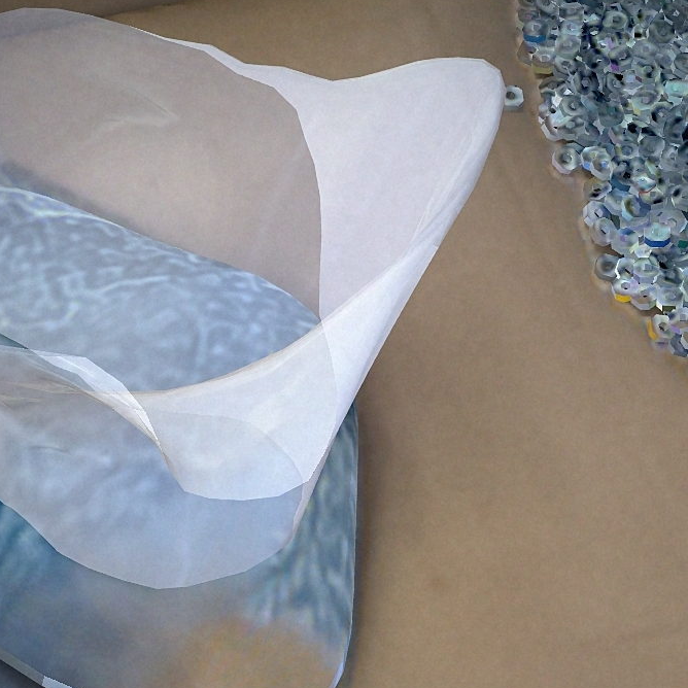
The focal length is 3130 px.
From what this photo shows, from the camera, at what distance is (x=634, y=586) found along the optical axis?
2.189ft

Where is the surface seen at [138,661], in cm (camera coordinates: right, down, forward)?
(-4.1, 6.3, 62.4)

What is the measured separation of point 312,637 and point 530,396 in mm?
86

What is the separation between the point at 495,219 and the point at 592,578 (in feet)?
0.301

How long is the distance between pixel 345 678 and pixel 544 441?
74mm

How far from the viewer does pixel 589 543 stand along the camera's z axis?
0.671 meters

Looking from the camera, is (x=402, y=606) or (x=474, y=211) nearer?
(x=402, y=606)

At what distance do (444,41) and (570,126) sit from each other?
0.121 ft

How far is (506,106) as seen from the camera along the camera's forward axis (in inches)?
28.57

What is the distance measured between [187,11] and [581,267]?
11.0 centimetres

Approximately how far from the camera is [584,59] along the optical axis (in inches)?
28.80

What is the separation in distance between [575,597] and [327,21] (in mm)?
156

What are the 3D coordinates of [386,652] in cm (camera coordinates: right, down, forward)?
(0.9, 6.4, 64.9)

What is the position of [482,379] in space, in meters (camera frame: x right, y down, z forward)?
(0.030, 0.008, 0.688)

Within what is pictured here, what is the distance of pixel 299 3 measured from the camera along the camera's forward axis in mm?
734

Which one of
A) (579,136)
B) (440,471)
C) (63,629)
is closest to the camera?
(63,629)

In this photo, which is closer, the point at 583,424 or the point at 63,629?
the point at 63,629

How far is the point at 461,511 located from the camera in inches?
26.37

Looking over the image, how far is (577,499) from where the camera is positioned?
676 mm

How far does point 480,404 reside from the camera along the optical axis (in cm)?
68.5

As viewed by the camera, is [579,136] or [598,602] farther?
[579,136]

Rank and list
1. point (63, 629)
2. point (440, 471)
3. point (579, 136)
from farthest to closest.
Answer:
1. point (579, 136)
2. point (440, 471)
3. point (63, 629)

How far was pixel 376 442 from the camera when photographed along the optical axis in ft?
2.216
